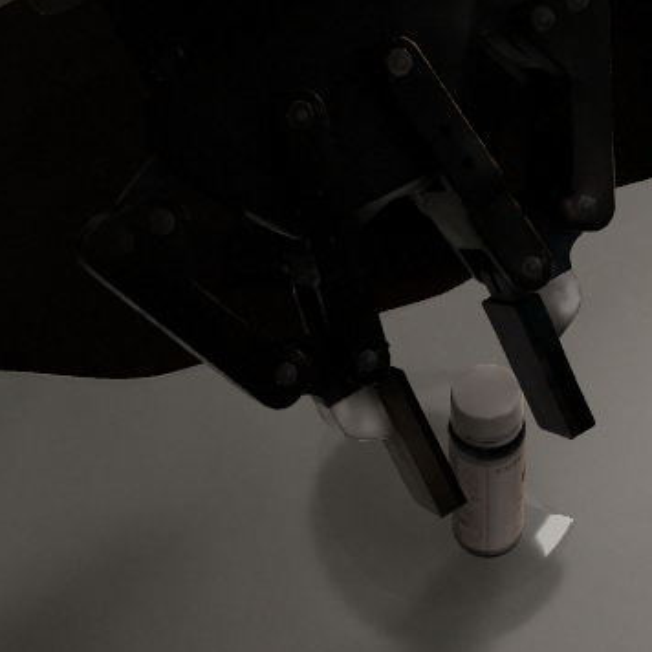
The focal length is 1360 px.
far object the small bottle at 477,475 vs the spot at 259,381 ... the small bottle at 477,475
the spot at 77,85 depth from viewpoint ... 1825 mm
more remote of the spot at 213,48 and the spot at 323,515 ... the spot at 323,515
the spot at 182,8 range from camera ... 282 mm
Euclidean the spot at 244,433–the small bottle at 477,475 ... 126 mm
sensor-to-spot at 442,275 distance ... 1547 mm
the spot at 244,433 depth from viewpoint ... 509 mm
